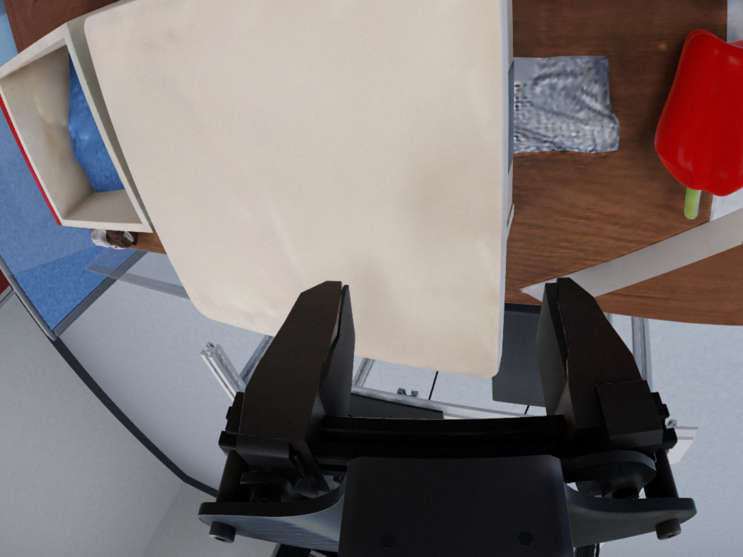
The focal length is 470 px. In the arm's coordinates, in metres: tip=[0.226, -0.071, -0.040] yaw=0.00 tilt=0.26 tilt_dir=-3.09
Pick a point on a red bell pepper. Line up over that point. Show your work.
Red bell pepper: at (722, 89)
Spot straight below the gripper: (462, 261)
Offset right in the image ≈ 0.084 m
Offset up in the image ≈ 0.047 m
Image right, in the arm's axes = (cos(yaw), sin(yaw)) = (cos(0.00), sin(0.00)) = (1.000, 0.000)
Image up, in the arm's axes = (-sin(yaw), cos(yaw)) = (0.000, 1.000)
Move = offset right * image right + offset up * image up = 0.084 * (1.000, 0.000) + 0.047 * (0.000, 1.000) = (0.084, 0.047) m
Target = tip + move = (0.226, -0.071) + (0.084, 0.047) = (0.310, -0.024) m
Length of the move = sqrt(0.084^2 + 0.047^2) = 0.096 m
Lined up already (within 0.02 m)? 0.096 >= 0.02, so no
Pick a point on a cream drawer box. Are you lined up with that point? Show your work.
Cream drawer box: at (304, 153)
Spot straight below the gripper: (462, 261)
Offset right in the image ≈ -0.049 m
Offset up in the image ≈ 0.030 m
Image right, in the arm's axes = (cos(yaw), sin(yaw)) = (cos(0.00), sin(0.00)) = (1.000, 0.000)
Image up, in the arm's axes = (-sin(yaw), cos(yaw)) = (0.000, 1.000)
Move = offset right * image right + offset up * image up = -0.049 * (1.000, 0.000) + 0.030 * (0.000, 1.000) = (-0.049, 0.030) m
Target = tip + move = (0.226, -0.071) + (-0.049, 0.030) = (0.177, -0.041) m
Length of the move = sqrt((-0.049)^2 + 0.030^2) = 0.057 m
Lined up (within 0.02 m)? 0.057 >= 0.02, so no
